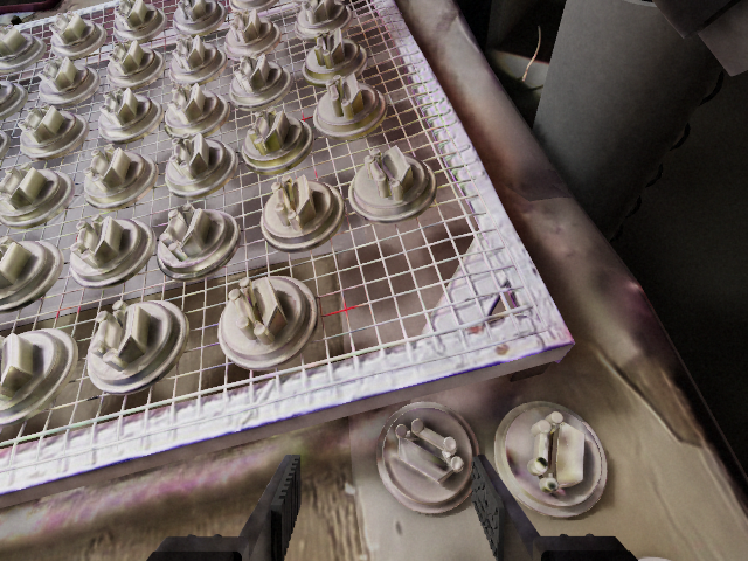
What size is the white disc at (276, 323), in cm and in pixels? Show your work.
Physical size ≈ 6.4 cm
Endpoints: (218, 323), (319, 323)
Apparent size = 319 - 218 = 101 px
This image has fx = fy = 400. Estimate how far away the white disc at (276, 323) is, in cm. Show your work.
Distance from the camera = focal length × physical size / apparent size = 400 × 6.4 / 101 = 25.3 cm
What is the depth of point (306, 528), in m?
0.251
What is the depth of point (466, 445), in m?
0.251
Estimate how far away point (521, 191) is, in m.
0.366
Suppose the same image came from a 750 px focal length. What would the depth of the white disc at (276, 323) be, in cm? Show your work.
Distance from the camera = focal length × physical size / apparent size = 750 × 6.4 / 101 = 47.5 cm
